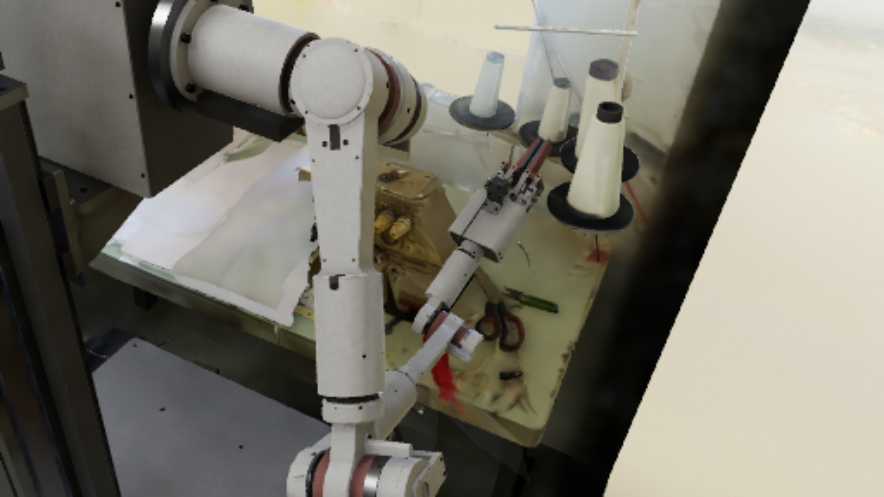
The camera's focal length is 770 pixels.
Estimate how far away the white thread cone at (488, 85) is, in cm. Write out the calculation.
Actual size ≈ 12.2 cm
Edges: (479, 117), (499, 53)
Apparent size = √((499 - 479)² + (117 - 53)²) = 67 px
Depth = focal length · actual size / apparent size = 770 · 12.2 / 67 = 140.2 cm
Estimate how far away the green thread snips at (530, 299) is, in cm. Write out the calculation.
Actual size ≈ 9.5 cm
Edges: (509, 293), (559, 309)
Apparent size = √((559 - 509)² + (309 - 293)²) = 52 px
Depth = focal length · actual size / apparent size = 770 · 9.5 / 52 = 140.7 cm
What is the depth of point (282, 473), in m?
1.47
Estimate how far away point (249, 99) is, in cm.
82.5
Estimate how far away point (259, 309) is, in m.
1.28
